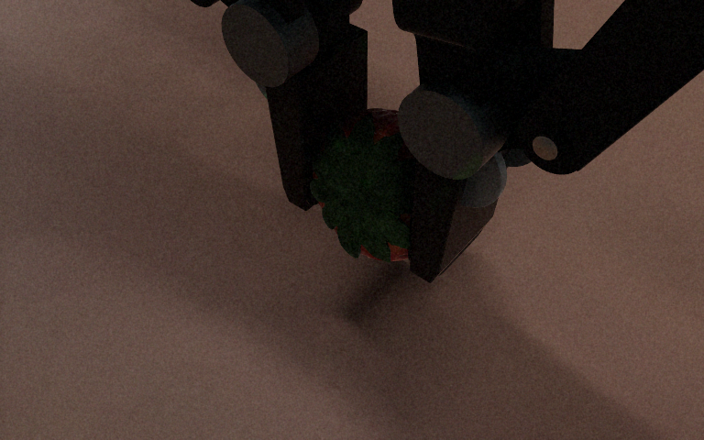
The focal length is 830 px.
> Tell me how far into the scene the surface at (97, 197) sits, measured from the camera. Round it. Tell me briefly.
Its depth is about 23 cm.
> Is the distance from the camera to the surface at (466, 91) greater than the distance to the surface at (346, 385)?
No
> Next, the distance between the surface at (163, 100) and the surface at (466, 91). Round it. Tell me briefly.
Estimated: 14 cm.
